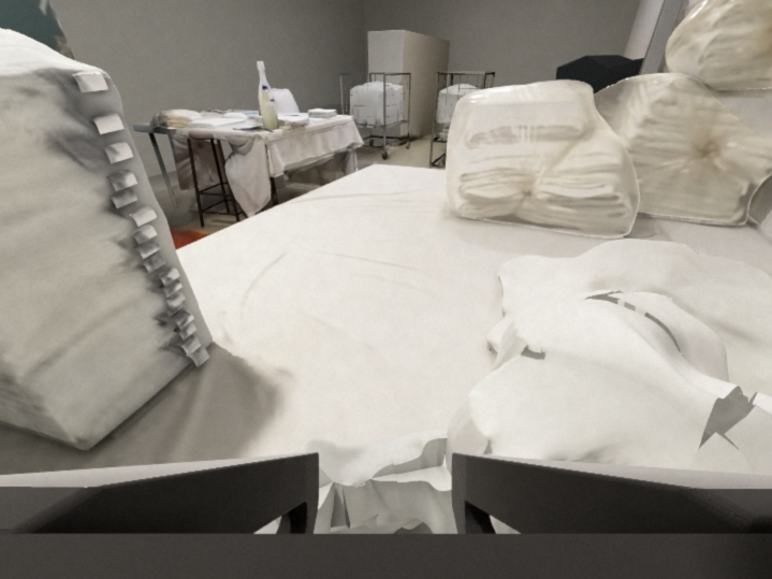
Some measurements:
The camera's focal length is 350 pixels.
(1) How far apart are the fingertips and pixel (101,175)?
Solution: About 43.9 cm
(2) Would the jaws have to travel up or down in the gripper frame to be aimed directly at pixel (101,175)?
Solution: Up
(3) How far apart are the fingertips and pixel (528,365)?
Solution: About 16.6 cm
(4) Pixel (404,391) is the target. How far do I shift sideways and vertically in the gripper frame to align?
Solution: 2.9 cm right, 7.2 cm down
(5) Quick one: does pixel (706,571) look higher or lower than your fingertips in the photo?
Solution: Lower
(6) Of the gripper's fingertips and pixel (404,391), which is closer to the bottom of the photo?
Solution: The gripper's fingertips
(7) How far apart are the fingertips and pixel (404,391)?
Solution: About 38.7 cm
